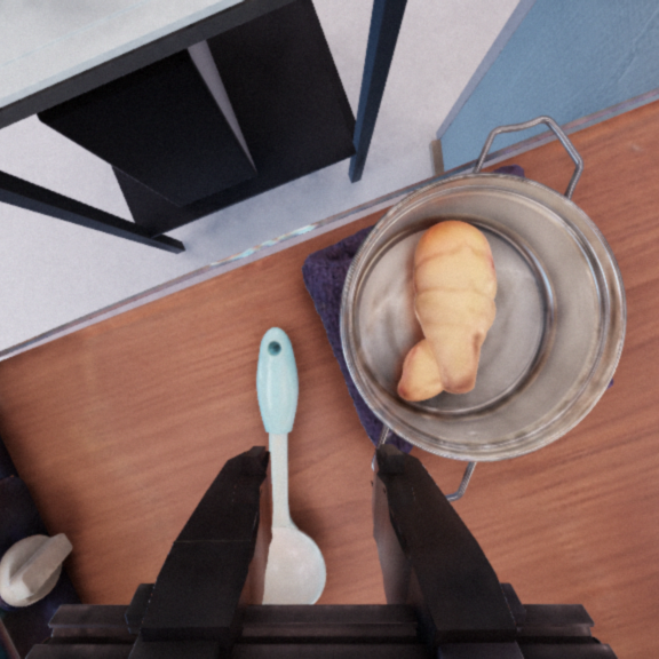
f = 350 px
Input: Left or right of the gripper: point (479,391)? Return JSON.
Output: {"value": "right"}
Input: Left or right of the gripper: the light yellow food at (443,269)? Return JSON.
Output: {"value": "right"}
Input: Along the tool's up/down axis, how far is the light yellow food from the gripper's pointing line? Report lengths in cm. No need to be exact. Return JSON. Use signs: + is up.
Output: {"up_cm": 6}
